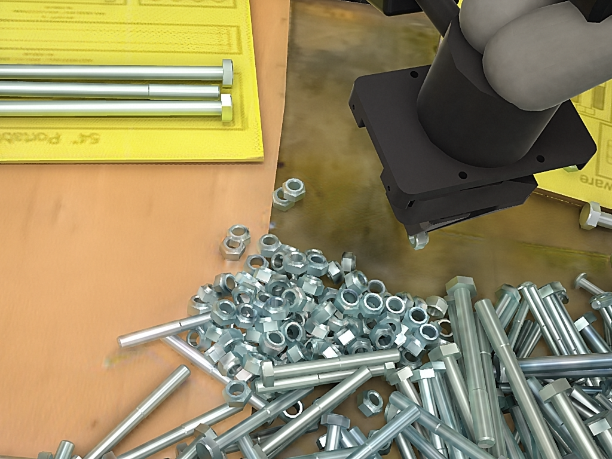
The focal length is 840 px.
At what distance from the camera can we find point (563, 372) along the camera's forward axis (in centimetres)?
46.7

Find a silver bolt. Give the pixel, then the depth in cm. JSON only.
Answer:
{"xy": [477, 387], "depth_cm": 43.7}

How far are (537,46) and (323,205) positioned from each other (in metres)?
0.226

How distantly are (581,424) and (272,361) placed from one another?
163 mm

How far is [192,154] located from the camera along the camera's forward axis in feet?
1.683

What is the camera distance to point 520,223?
0.539 meters

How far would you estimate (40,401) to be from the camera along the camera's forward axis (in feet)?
1.416

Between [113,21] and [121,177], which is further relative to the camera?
[113,21]

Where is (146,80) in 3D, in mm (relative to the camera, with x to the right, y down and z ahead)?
(-101, -94, 536)

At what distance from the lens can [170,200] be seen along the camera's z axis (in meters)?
0.502

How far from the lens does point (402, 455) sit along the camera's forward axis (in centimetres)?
44.4

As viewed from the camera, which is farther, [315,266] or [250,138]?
[250,138]

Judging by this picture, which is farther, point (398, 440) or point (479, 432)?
point (398, 440)

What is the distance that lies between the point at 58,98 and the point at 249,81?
0.120m

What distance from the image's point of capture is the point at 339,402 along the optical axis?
0.446 metres

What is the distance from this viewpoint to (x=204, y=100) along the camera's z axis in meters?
0.531

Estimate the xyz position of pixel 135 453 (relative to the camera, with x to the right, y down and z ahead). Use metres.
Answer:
(-0.084, 0.110, 0.415)

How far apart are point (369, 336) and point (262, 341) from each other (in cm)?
6.1

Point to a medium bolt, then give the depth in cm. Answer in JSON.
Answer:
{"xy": [593, 212], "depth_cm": 53.1}
